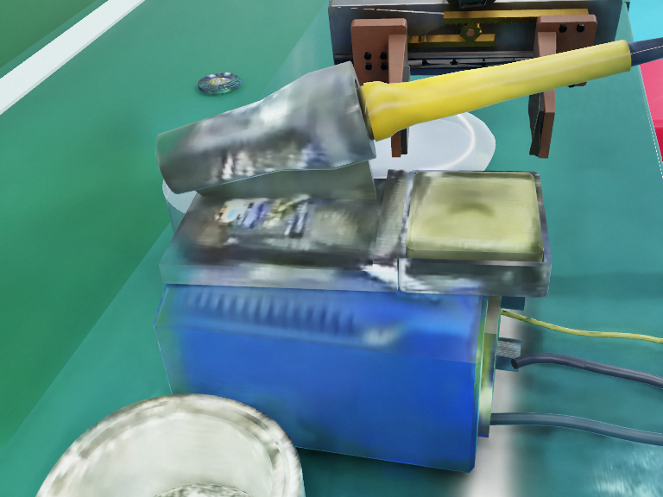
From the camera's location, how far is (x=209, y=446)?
0.337 metres

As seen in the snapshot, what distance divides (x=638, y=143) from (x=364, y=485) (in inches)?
14.63

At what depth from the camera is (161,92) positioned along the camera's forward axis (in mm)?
726

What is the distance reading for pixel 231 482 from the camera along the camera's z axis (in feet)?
1.145

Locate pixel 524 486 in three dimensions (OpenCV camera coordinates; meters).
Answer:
(0.086, 0.106, 0.345)

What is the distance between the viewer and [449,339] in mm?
317

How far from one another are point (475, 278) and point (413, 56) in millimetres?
145

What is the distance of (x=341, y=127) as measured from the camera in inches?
11.78

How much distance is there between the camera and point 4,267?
1.678 feet

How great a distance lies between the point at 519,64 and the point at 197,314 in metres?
0.171

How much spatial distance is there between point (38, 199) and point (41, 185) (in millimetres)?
22

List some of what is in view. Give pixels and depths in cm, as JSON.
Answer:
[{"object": "yellow soldering iron", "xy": [444, 99], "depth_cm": 30.6}]

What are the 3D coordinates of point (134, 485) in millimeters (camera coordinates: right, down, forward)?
(-86, 104, 339)

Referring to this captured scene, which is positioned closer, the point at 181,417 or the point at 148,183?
the point at 181,417

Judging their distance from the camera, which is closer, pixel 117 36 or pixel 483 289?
pixel 483 289

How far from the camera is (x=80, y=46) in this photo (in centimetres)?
83.3

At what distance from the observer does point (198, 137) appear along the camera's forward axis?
314 millimetres

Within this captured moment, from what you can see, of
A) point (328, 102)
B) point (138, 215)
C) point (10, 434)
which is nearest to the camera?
point (328, 102)
